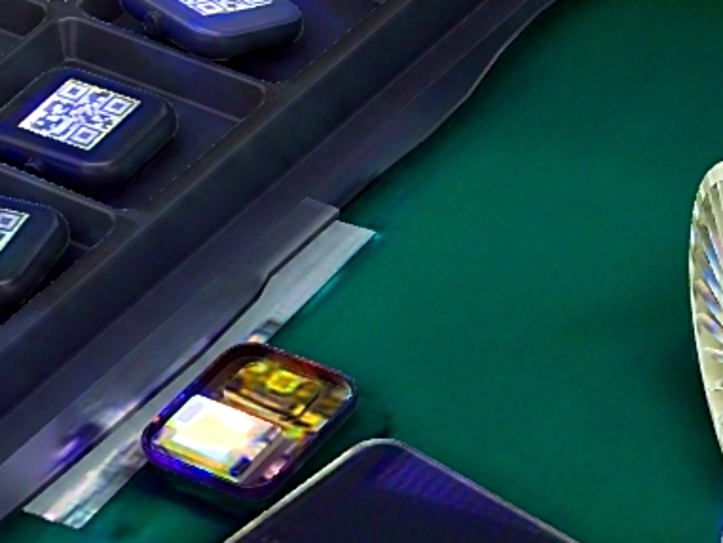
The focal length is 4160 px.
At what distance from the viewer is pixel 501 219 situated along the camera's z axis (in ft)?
3.469

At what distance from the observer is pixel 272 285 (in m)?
1.042

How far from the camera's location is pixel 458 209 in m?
1.062

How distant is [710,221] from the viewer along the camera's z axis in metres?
0.944

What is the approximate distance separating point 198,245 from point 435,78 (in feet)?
0.295

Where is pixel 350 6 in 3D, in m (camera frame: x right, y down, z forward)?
(-0.003, -0.071, 1.119)

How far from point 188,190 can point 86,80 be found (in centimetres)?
5.5

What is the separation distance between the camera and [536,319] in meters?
1.025

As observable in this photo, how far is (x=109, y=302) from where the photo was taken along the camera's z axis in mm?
1028

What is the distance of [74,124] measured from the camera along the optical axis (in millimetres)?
1069

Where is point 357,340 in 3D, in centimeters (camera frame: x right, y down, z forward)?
(-0.1, 1.7, 102.4)

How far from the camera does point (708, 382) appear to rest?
0.969 m
